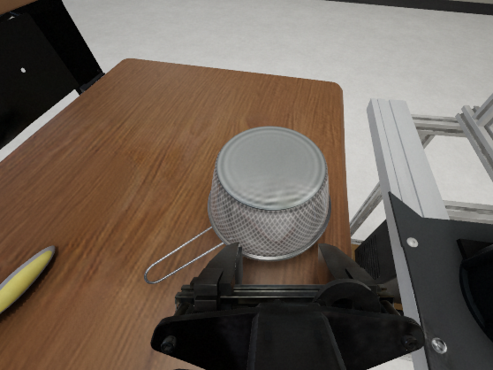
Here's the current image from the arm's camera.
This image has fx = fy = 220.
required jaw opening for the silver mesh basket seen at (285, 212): 9 centimeters
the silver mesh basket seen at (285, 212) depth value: 14 centimeters
